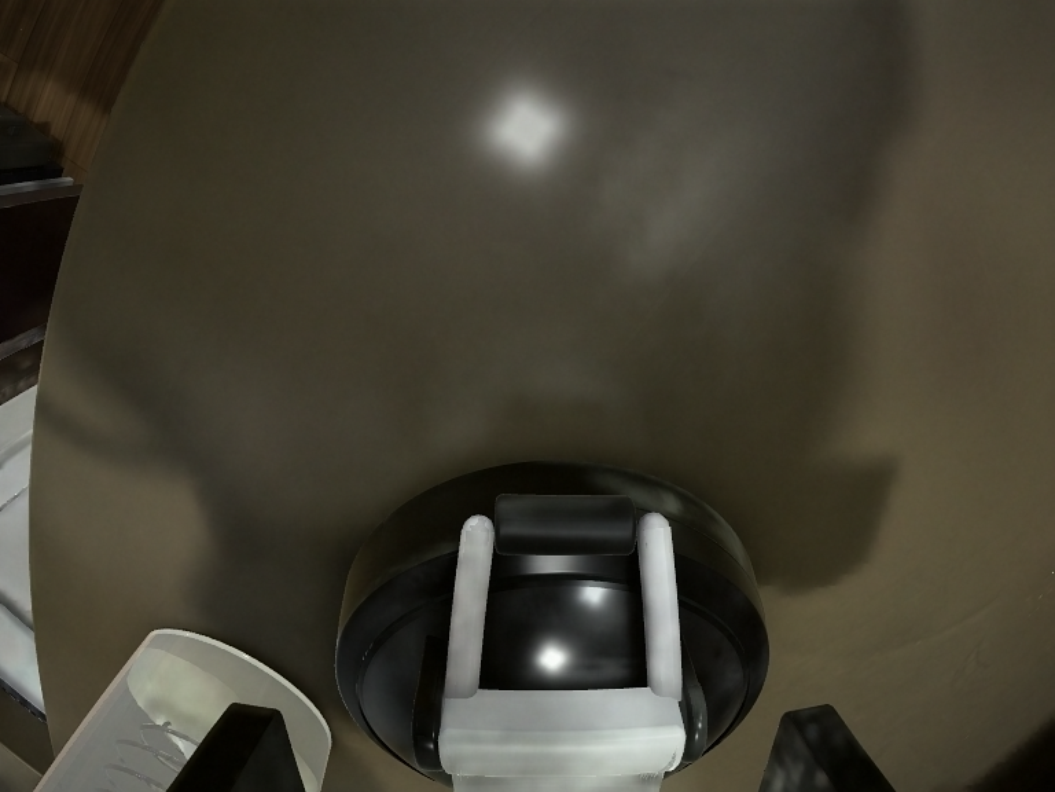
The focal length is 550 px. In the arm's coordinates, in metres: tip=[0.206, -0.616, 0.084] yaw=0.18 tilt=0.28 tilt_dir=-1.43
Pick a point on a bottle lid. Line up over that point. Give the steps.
Bottle lid: pixel (568, 679)
Spot straight below the gripper: (529, 704)
Gap right in the picture ≈ 0.006 m
Gap up in the picture ≈ -0.001 m
Picture right, in the arm's axes = (cos(yaw), sin(yaw)) = (cos(0.18), sin(0.18)) = (0.984, 0.179)
Picture up, in the arm's axes = (-sin(yaw), cos(yaw)) = (-0.179, 0.984)
Move = gap right × picture right + gap up × picture up = 0.006 × (0.984, 0.179) + (-0.001) × (-0.179, 0.984) = (0.006, 0.000) m
New position = tip + move = (0.206, -0.616) + (0.006, 0.000) = (0.212, -0.616) m
Length of the move = √(0.006² + 0.000²) = 0.006 m
Lined up before moving (within 0.02 m)? 0.006 < 0.02, so yes
